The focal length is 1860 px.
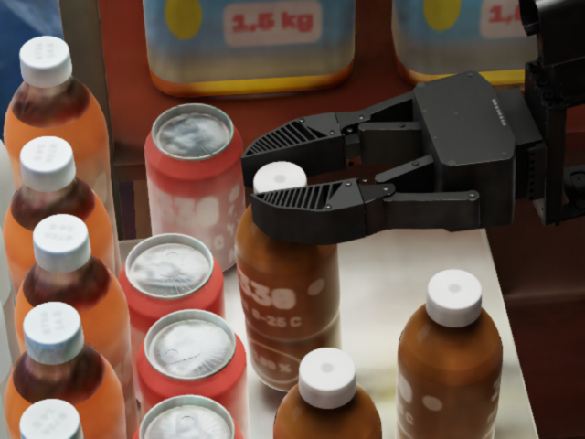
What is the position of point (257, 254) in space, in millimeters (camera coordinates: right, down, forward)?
(-21, 21, 1099)

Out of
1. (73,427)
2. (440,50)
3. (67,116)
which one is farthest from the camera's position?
(440,50)

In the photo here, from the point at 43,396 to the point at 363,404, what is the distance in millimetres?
178

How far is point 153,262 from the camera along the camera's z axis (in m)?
1.152

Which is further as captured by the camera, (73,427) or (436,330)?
(436,330)

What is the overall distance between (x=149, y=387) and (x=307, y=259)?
0.391 ft

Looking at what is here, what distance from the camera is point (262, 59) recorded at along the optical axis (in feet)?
4.445

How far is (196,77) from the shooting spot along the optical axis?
1.362 m

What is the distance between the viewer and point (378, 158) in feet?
3.648

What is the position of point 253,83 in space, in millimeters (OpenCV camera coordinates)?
(-29, -100, 1371)

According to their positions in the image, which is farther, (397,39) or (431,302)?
(397,39)

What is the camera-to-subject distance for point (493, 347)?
42.35 inches

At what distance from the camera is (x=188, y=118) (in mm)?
1244

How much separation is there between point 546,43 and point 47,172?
11.36 inches

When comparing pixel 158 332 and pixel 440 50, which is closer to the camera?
pixel 158 332

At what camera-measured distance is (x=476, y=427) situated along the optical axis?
1.104m

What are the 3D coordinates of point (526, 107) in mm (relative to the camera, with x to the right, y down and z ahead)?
(137, -66, 1092)

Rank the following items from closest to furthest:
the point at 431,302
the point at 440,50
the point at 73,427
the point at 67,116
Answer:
the point at 73,427
the point at 431,302
the point at 67,116
the point at 440,50

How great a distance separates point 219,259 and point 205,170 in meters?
0.084

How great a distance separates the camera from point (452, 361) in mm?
1065

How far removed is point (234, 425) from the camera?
105.4 cm

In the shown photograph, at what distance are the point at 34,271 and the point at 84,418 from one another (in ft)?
0.317

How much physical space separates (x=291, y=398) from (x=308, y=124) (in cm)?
16.9
